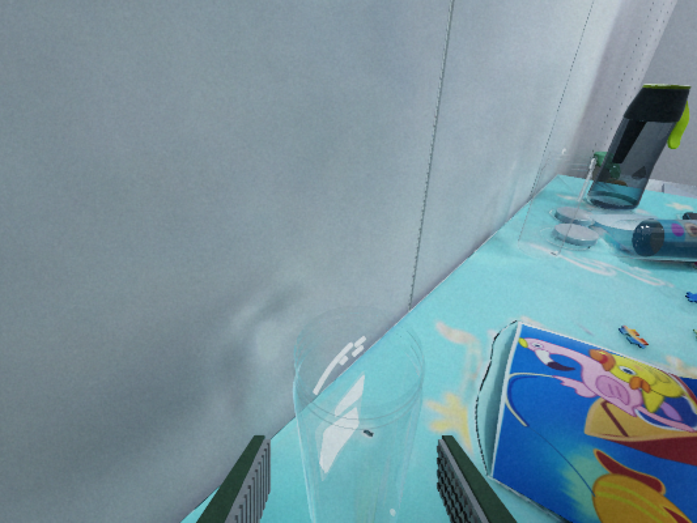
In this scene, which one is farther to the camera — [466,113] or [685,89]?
[685,89]

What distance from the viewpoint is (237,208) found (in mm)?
126

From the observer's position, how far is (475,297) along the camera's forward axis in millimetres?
322

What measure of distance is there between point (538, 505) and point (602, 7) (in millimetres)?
640

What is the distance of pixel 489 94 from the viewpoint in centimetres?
27.2

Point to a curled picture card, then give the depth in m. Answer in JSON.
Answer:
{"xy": [603, 407], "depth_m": 0.198}

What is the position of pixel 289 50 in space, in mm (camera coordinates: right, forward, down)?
(-22, 119, -80)

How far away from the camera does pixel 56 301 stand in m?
0.092

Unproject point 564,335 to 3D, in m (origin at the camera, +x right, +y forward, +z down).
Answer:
(0.188, 0.274, 0.064)

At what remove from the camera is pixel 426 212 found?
0.261 metres

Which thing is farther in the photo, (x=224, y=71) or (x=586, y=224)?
(x=586, y=224)

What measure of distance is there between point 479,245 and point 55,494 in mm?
430

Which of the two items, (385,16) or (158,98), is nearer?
(158,98)

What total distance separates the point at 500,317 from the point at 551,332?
0.042m

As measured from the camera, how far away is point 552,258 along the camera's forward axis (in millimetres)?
388

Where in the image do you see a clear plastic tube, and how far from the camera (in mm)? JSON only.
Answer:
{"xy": [339, 416], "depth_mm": 91}

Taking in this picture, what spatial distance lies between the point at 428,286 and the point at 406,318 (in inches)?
2.07

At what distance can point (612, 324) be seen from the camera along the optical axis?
0.949ft

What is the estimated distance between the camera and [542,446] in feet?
0.602
